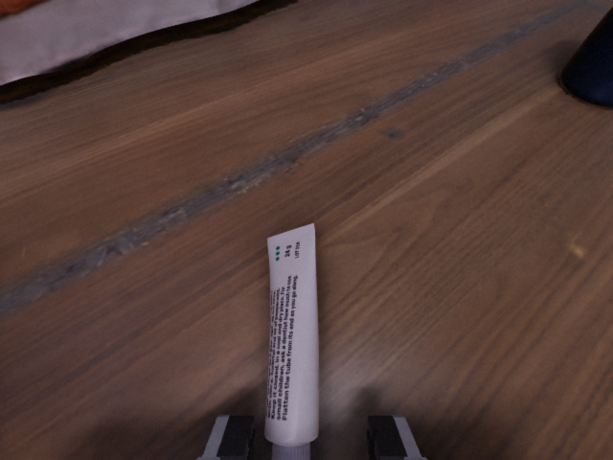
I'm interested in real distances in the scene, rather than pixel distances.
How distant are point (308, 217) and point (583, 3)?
1.737 ft

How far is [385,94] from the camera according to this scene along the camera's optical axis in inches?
9.49

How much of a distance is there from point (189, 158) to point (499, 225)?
0.794ft

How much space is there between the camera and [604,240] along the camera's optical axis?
0.568 feet

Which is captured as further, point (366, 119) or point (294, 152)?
point (366, 119)

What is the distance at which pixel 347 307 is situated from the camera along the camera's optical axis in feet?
0.484

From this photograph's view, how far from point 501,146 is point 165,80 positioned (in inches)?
12.66

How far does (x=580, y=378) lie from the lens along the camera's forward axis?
13.4cm

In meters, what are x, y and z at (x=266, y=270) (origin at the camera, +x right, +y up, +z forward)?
(-0.026, -0.026, 0.156)

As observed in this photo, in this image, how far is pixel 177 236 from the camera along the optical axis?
6.52 inches

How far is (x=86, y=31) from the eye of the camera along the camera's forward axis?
0.222 metres

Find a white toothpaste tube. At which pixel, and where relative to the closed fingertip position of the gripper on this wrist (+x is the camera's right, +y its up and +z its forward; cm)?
[289,370], offset (-1.0, 2.0, 0.6)

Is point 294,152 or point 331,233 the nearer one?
point 331,233

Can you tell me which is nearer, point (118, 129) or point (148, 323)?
point (148, 323)

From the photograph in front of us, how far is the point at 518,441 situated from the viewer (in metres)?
0.120

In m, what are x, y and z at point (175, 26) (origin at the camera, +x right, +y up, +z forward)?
(-0.155, 0.242, 0.289)

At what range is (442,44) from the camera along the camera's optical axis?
28.6cm

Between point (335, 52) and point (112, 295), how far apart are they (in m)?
0.309
